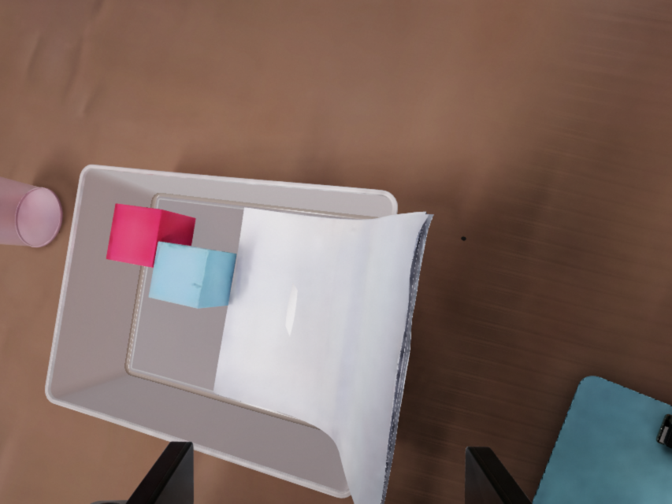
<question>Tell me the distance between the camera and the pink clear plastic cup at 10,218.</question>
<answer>Approx. 48.5 centimetres</answer>
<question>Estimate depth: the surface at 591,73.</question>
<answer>Approx. 39.8 centimetres</answer>
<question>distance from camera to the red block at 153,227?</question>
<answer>Approx. 43.5 centimetres</answer>
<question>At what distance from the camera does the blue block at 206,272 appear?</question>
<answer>Approx. 42.2 centimetres</answer>
